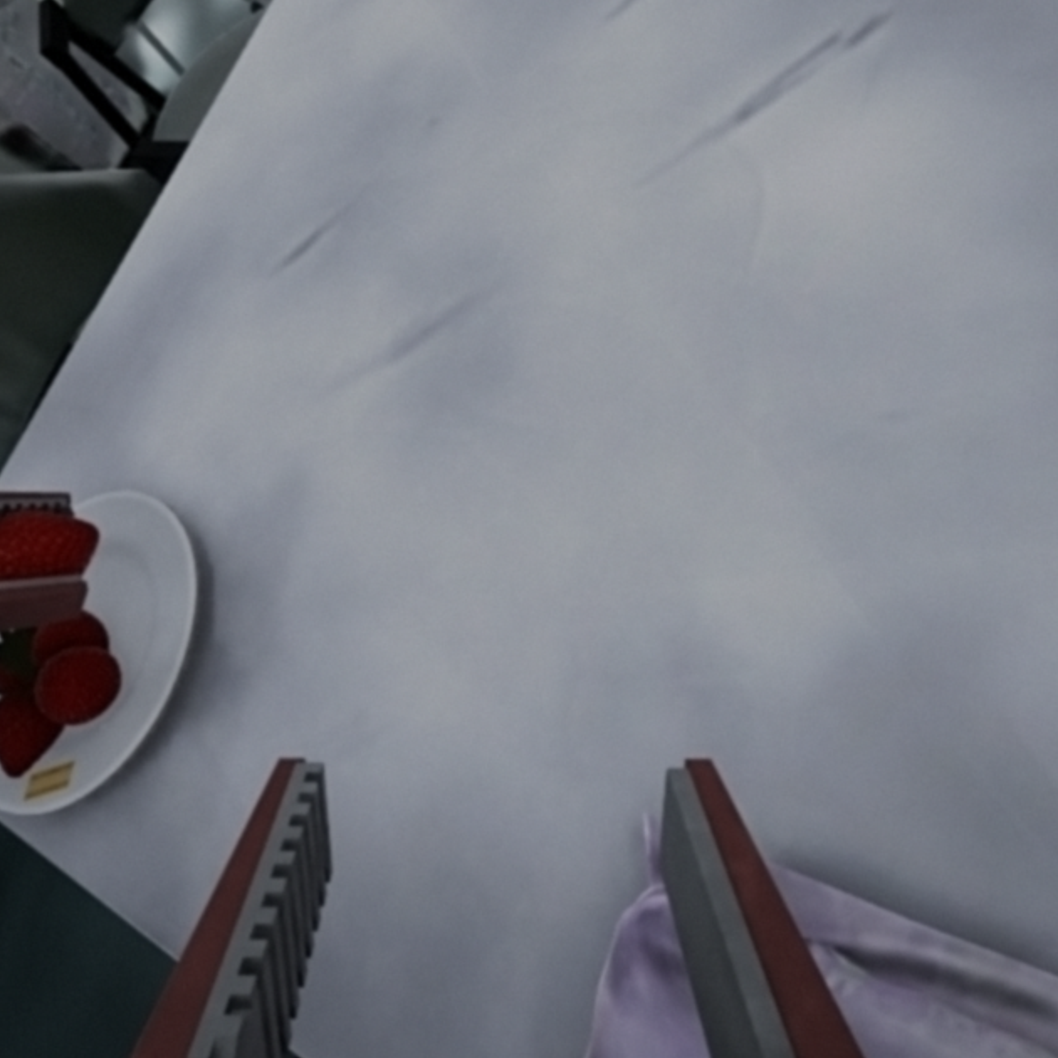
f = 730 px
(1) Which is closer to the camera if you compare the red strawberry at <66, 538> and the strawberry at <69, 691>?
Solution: The red strawberry is in front.
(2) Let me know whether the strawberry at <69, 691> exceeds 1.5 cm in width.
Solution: Yes
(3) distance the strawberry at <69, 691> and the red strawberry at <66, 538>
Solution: It's about 106 mm.
